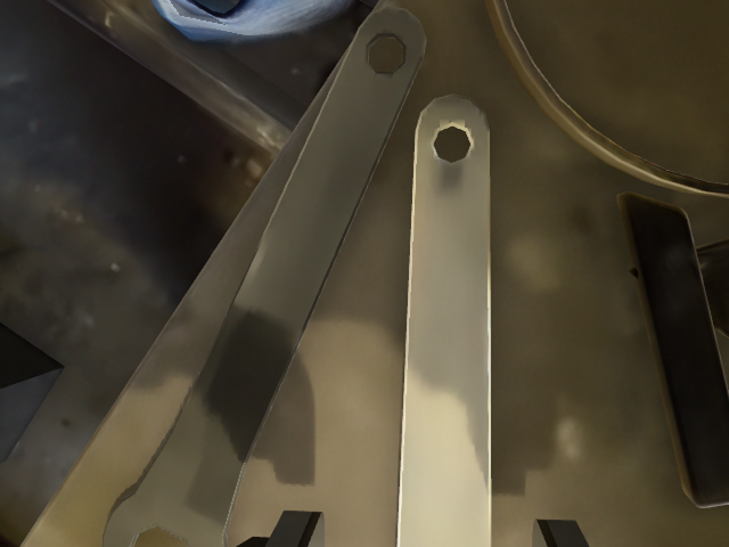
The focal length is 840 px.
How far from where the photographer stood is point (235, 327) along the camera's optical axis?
17.5 cm

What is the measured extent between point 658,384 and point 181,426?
0.324 ft

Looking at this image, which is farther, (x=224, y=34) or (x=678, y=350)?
(x=224, y=34)

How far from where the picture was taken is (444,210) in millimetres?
169

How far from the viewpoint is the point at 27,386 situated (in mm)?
924

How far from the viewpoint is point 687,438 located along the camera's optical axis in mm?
162

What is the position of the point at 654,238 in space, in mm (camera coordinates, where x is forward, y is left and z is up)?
(159, -55, 7)

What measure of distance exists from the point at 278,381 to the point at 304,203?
0.037m

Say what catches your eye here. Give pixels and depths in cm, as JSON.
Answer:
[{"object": "large round metal ring", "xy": [565, 124], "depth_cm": 16.0}, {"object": "grey flat wrench", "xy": [453, 260], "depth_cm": 17.0}]

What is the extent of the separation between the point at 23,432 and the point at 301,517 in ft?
3.157

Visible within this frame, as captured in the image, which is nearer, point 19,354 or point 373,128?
point 373,128

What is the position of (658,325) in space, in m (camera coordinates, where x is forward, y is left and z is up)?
(0.161, -0.056, -0.010)

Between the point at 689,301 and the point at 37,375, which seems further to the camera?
the point at 37,375

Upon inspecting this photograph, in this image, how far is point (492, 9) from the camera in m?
0.160

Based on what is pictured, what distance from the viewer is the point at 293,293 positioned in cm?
17.4

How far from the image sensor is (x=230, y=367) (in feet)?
0.578

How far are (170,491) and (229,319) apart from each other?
0.039m

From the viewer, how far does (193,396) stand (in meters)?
0.177
